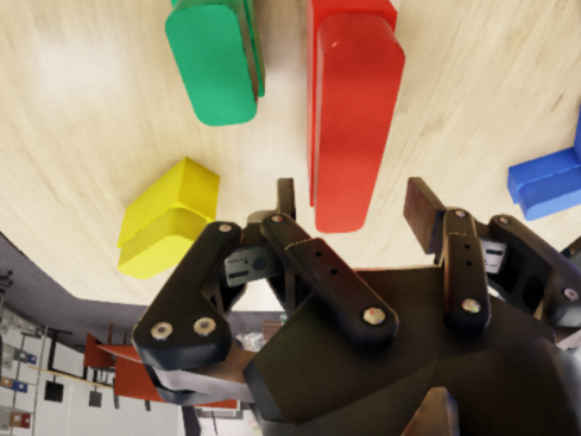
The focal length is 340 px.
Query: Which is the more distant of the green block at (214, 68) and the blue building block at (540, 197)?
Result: The blue building block
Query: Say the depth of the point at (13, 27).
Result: About 124 millimetres
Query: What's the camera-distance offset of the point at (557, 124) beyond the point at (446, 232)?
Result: About 84 millimetres
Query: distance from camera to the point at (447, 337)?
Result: About 74 millimetres
